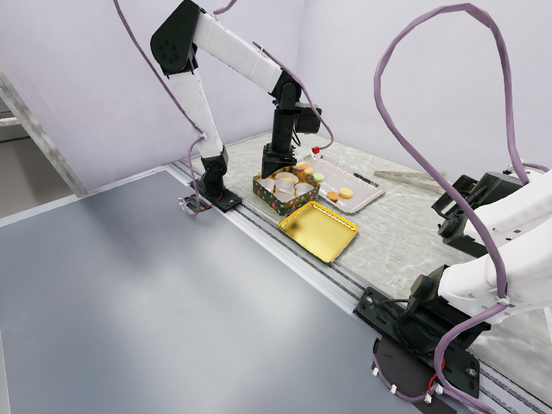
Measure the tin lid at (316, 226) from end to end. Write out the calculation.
Real size ≈ 18.0 cm
Edges: (295, 211), (344, 248)
Size in the image = √((344 − 295)² + (248 − 211)²) = 61 px
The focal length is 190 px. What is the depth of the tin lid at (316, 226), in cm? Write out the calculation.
Distance = focal length × real size / size in the image = 190 × 18.0 / 61 = 56.1 cm
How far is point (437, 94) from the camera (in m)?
0.741
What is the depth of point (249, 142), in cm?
99.9
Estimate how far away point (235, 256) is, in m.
0.478
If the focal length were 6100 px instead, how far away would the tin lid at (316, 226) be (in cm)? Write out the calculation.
Distance = focal length × real size / size in the image = 6100 × 18.0 / 61 = 1800.0 cm
